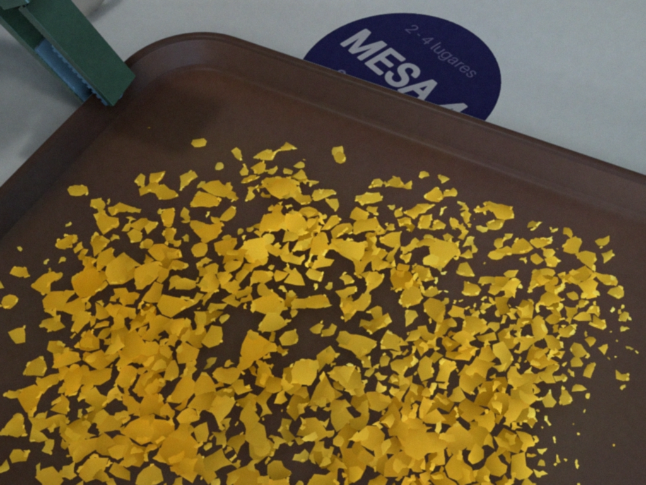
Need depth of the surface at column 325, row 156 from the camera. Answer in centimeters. 51
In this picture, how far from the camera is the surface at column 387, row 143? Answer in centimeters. 51
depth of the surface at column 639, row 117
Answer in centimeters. 52
